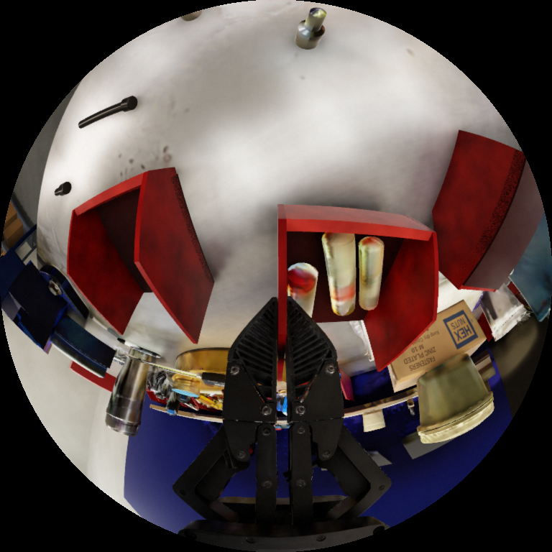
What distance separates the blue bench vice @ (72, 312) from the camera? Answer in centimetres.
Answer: 23.3 cm
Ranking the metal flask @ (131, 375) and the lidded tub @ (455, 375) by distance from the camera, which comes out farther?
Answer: the metal flask
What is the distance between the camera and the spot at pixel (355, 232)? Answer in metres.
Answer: 0.093 m
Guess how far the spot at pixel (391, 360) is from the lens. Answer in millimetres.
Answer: 130 mm
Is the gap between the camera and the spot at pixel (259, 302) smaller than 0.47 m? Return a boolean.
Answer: true
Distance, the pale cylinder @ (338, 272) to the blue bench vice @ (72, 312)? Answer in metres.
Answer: 0.491 m
